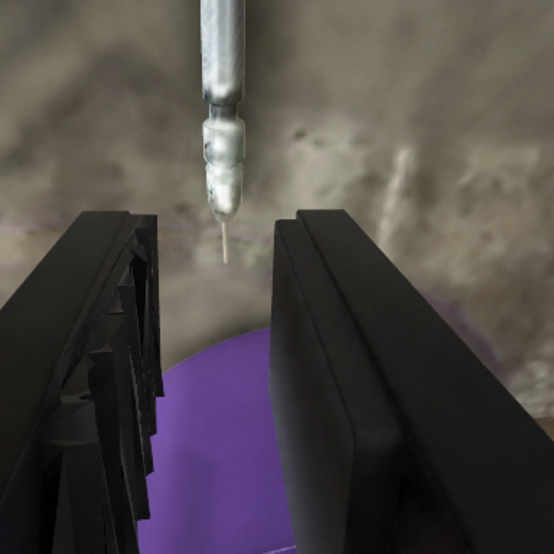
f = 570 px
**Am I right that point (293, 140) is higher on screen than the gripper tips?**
yes

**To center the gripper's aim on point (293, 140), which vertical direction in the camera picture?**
up

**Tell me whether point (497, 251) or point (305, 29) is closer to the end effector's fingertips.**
point (305, 29)

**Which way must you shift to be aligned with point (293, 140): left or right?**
right

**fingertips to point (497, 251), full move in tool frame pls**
7.0 cm right; 1.2 cm down; 5.8 cm forward

